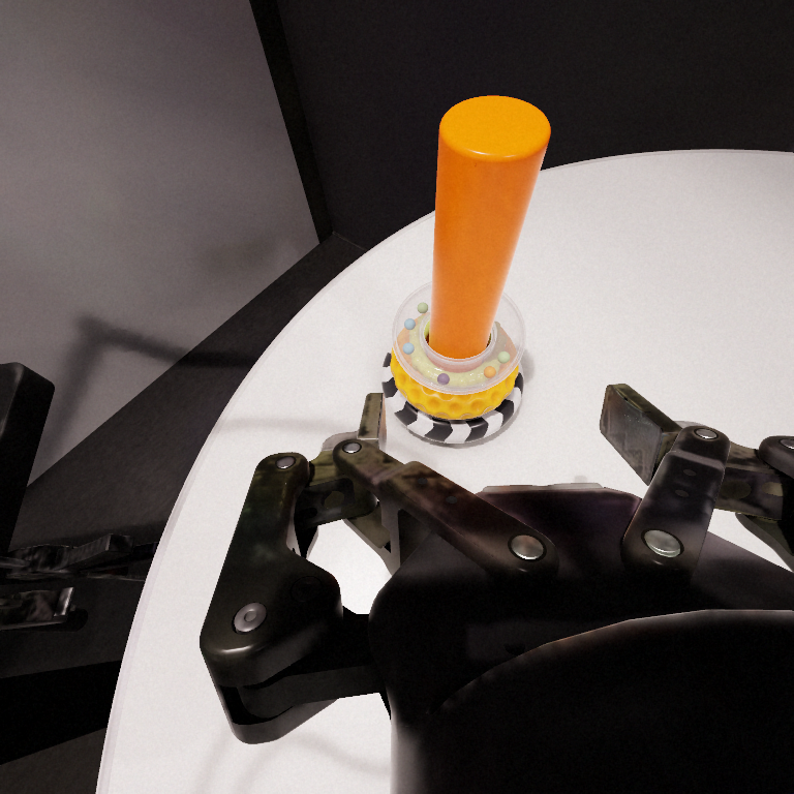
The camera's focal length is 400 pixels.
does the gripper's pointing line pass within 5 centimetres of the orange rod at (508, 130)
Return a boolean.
false

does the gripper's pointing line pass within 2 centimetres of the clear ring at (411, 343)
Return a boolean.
false

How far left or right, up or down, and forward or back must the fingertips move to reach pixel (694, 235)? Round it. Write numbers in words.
twenty-four centimetres right, five centimetres up, twenty-five centimetres forward

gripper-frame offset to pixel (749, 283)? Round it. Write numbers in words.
twenty-six centimetres right, one centimetre up, twenty centimetres forward

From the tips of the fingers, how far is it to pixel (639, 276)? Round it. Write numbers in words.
twenty-seven centimetres

